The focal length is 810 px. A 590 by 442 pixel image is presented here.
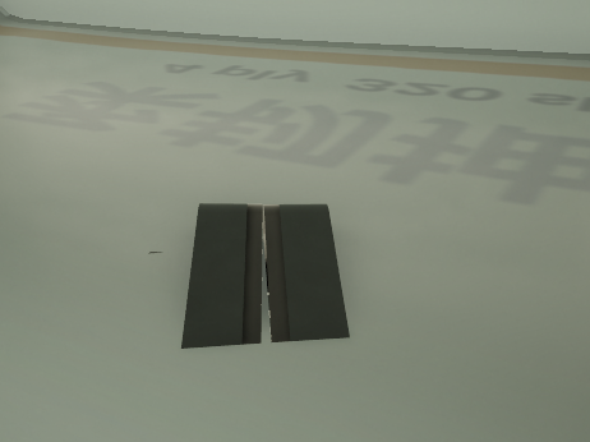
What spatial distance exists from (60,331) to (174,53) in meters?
0.120

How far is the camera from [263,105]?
0.135 m

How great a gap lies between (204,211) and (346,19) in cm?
11.0

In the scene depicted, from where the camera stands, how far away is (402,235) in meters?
0.087

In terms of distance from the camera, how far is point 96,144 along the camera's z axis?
4.52 inches

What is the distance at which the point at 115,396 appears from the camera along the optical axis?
6.1 centimetres

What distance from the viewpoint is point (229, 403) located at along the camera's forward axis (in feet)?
0.199

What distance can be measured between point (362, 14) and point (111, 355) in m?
0.130

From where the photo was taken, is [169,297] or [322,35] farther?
[322,35]

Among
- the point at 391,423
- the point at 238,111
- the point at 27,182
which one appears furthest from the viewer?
the point at 238,111

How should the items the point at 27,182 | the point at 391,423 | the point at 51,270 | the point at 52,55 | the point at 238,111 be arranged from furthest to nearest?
the point at 52,55 → the point at 238,111 → the point at 27,182 → the point at 51,270 → the point at 391,423

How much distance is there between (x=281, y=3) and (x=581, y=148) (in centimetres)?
9.5

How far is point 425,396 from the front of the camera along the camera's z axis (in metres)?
0.061

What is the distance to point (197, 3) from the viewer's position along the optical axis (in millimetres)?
197

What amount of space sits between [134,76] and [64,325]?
96mm

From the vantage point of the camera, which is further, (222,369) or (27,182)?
(27,182)

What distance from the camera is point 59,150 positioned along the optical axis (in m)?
0.113

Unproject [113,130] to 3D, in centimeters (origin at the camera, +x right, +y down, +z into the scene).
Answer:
(-2.7, -1.4, 12.1)

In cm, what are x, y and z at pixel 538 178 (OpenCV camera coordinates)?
(3.0, -0.5, 10.2)

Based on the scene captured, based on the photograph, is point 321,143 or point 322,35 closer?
point 321,143

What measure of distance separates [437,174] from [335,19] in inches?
3.49

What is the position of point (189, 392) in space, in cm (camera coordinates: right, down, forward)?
(-0.8, 1.3, 6.2)

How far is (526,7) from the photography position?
16.3 centimetres
